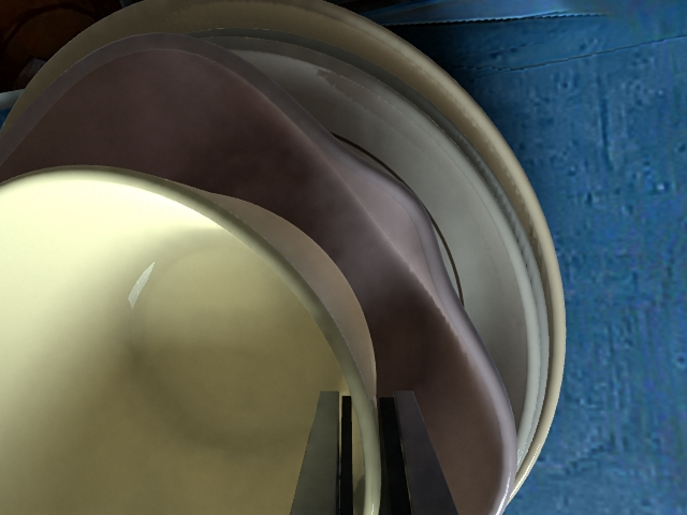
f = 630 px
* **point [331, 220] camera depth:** 20.7cm
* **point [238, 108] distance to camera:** 18.2cm
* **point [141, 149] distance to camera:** 19.2cm
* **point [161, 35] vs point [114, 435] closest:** Point [161, 35]
